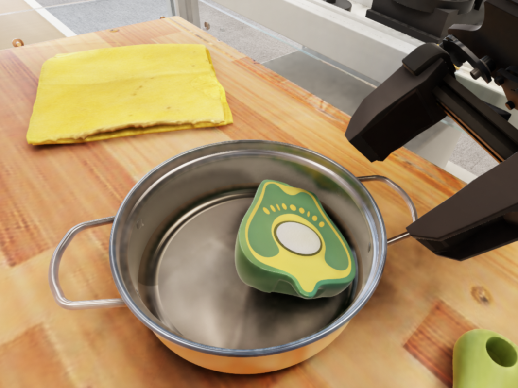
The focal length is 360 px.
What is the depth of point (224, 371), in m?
0.119
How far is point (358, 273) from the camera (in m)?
0.156
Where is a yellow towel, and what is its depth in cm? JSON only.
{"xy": [125, 88], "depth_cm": 23.6}
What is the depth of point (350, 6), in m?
0.498
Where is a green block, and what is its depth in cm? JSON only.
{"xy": [294, 247], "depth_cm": 13.5}
